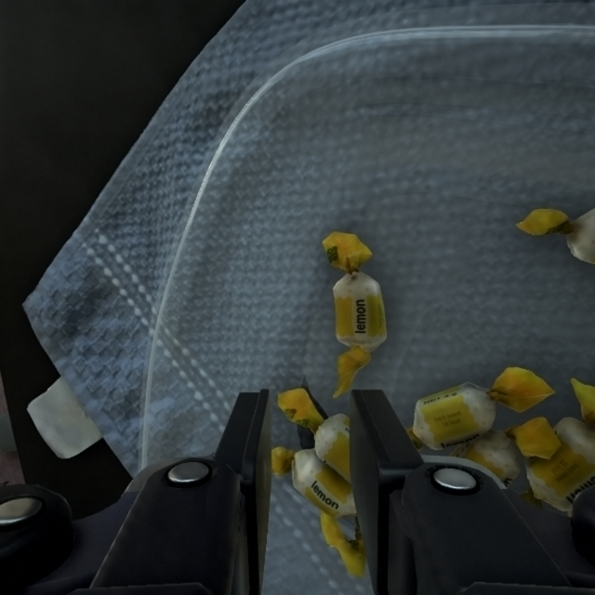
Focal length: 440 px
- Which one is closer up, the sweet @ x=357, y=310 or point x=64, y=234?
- The sweet @ x=357, y=310.
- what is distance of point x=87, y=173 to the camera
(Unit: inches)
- 7.4 in.
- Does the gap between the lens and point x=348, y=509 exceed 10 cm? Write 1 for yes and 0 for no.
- 1
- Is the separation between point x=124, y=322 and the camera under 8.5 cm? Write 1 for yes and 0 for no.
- 0
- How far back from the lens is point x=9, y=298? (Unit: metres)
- 0.219 m.
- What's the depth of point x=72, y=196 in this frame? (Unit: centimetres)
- 19.4 cm.
